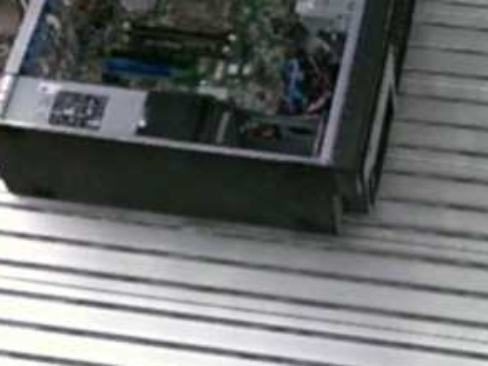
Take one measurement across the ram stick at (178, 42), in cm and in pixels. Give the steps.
True size: about 12.8 cm
Opposite edges: (128, 37), (222, 48)
Size in pixels = sqrt((222 - 128)^2 + (48 - 37)^2) = 95 px
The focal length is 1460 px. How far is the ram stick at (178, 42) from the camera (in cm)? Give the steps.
Depth = focal length * true size / size in pixels = 1460 * 12.8 / 95 = 196.7 cm
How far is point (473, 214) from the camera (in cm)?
184.9
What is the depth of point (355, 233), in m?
1.840
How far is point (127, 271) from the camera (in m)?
1.820
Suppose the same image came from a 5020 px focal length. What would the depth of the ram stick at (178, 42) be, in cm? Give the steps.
Depth = focal length * true size / size in pixels = 5020 * 12.8 / 95 = 676.4 cm
